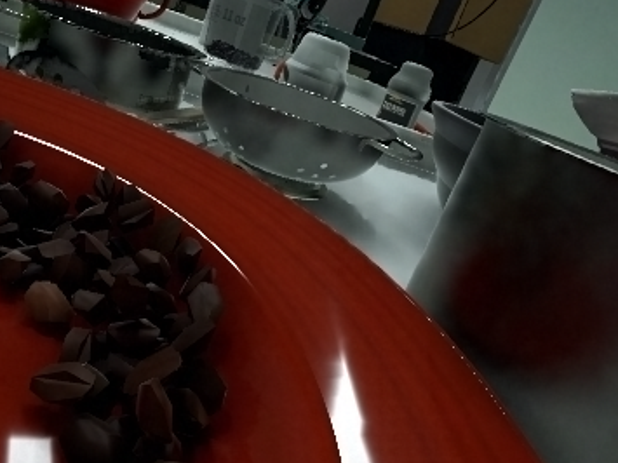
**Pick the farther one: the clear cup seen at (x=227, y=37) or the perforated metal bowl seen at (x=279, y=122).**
the clear cup

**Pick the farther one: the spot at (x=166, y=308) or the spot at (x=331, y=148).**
the spot at (x=331, y=148)

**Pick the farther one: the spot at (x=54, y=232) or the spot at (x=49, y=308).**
the spot at (x=54, y=232)

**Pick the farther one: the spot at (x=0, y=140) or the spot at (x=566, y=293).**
the spot at (x=0, y=140)

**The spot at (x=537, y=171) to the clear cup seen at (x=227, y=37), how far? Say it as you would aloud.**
five hundred four millimetres

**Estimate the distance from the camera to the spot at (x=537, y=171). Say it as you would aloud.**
one hundred five millimetres

